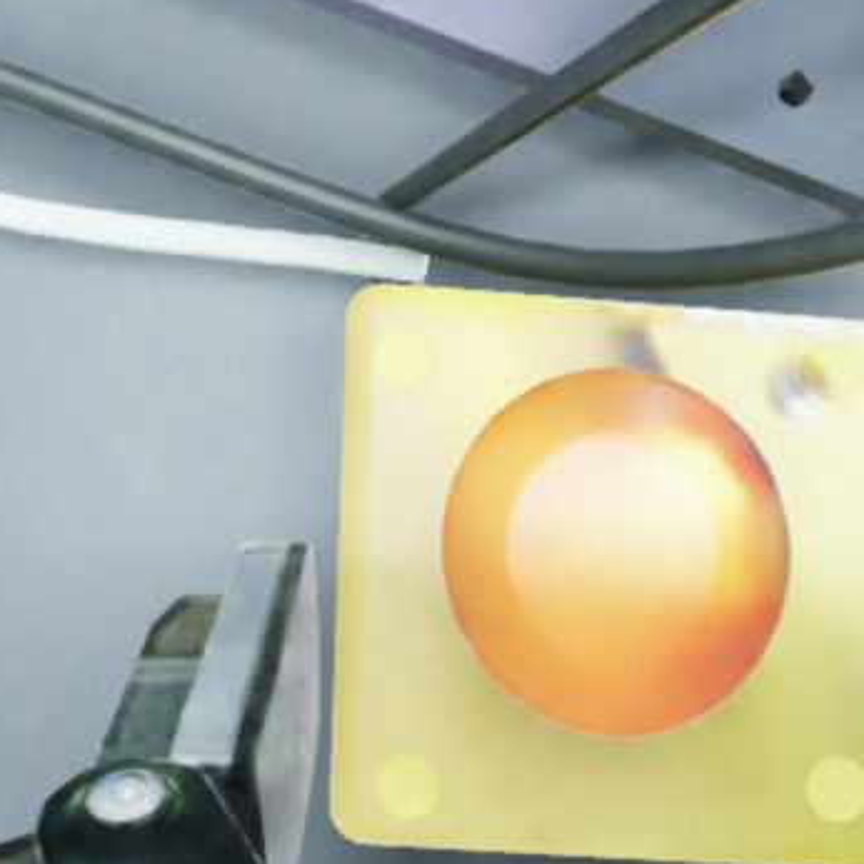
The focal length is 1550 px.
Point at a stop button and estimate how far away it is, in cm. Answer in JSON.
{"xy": [735, 528], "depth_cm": 16.2}
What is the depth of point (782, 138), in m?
0.246
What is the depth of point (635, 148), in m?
0.257
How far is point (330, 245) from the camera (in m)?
0.249
